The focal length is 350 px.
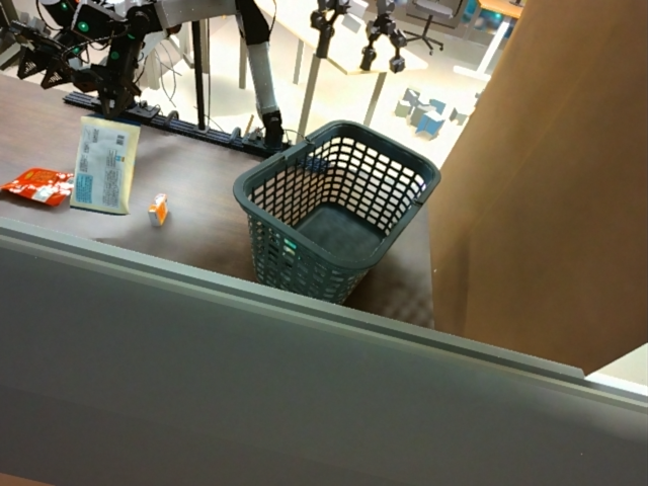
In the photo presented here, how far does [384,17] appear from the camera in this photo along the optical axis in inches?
67.16

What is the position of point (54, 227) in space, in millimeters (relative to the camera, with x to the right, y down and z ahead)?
(-636, -37, 817)

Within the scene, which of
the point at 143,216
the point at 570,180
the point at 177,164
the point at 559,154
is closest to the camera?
the point at 570,180

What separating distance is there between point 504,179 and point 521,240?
0.578 feet

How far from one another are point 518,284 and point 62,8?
45.70 inches

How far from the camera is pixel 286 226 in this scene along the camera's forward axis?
1.910ft

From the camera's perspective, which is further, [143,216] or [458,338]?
[143,216]

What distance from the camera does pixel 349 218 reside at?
1.01 meters

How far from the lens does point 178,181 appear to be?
1005 mm

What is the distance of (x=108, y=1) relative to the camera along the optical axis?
934mm

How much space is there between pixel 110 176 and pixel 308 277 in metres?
0.52

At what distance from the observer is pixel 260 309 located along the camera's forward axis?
381 millimetres

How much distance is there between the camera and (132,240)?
32.98 inches

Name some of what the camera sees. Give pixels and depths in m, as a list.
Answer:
- orange tissue packet [160,205]: 0.863 m
- red candy bag [29,180]: 0.875 m
- grey plastic basket [335,237]: 0.945 m

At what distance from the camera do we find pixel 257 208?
0.60 metres

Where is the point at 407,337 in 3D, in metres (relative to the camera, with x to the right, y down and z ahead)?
(0.089, 0.100, 0.368)

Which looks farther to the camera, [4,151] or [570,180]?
[4,151]

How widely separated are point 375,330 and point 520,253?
0.38 meters
